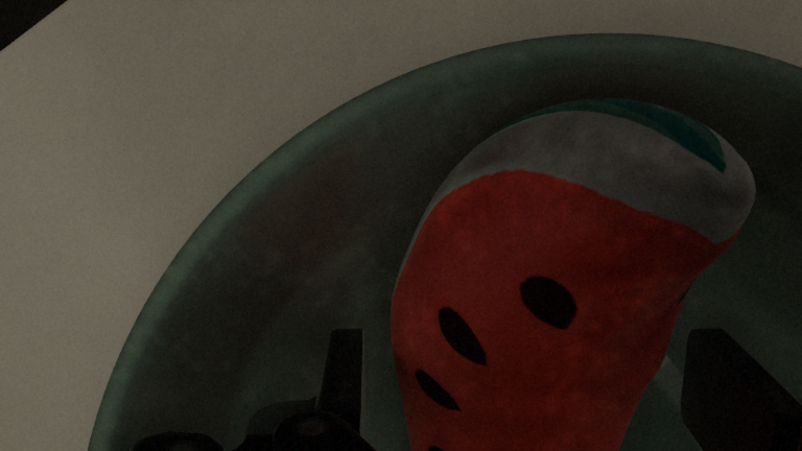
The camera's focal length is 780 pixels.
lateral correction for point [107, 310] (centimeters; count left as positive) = 10
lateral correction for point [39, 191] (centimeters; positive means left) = 12
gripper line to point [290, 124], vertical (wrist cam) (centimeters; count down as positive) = -4
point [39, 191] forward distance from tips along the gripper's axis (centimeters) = 5
